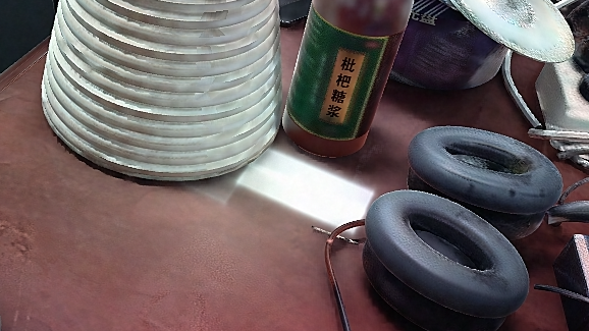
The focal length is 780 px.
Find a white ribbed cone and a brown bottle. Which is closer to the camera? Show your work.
White ribbed cone: at (127, 77), depth: about 44.7 cm
Brown bottle: at (326, 120), depth: about 50.7 cm
Compare the depths: 44.7 < 50.7
Answer: white ribbed cone
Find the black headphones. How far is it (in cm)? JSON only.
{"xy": [464, 195], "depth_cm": 46.0}
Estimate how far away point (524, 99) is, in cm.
62.4
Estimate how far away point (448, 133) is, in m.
0.495
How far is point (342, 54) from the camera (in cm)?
47.2
